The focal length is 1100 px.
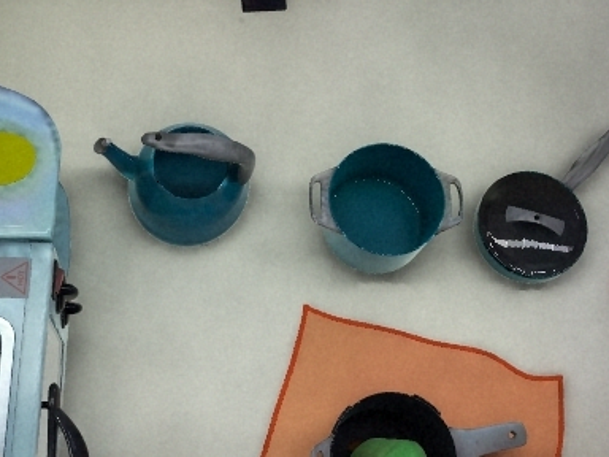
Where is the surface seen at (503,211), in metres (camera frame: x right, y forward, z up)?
(0.199, 1.102, 0.017)

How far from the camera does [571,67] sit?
3.939ft

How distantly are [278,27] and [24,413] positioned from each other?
1.737 ft

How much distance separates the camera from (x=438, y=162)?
1.15 metres

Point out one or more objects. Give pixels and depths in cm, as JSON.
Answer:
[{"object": "teal pot", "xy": [387, 229], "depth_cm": 112.0}, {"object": "teal frying pan", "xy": [589, 162], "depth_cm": 114.2}, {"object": "teal kettle", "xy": [213, 180], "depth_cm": 111.4}]

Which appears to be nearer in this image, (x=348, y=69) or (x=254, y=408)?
(x=254, y=408)

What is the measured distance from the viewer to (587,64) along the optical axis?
1204 mm

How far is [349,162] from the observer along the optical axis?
3.528 feet

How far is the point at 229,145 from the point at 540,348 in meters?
0.38

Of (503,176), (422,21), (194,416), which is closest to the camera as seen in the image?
(194,416)

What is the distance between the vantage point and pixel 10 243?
868mm

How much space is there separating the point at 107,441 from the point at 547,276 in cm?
45.9

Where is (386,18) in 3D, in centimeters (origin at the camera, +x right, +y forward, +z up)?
(8.9, 119.3, 22.8)

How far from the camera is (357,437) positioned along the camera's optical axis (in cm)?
105.2

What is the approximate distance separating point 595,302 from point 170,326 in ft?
1.42

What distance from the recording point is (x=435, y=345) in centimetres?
109.0

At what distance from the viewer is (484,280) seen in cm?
111.8

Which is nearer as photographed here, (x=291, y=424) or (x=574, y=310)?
(x=291, y=424)
